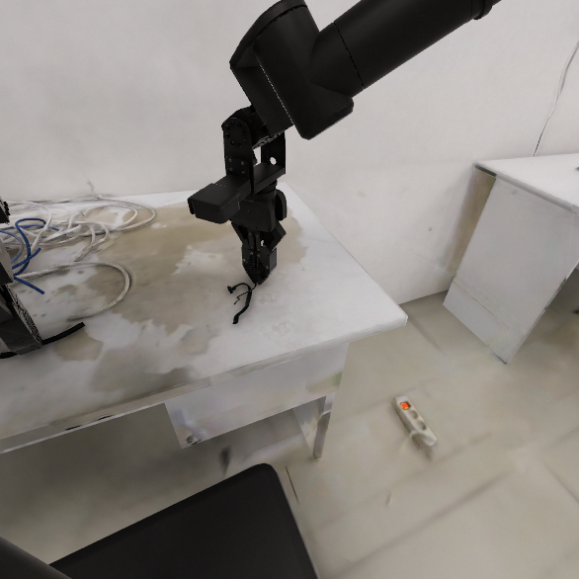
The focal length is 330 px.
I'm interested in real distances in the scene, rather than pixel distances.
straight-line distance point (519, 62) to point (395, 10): 112 cm
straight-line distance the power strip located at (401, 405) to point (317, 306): 81 cm
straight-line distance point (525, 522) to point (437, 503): 25 cm
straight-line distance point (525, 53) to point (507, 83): 9 cm
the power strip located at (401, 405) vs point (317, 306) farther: the power strip located at (401, 405)
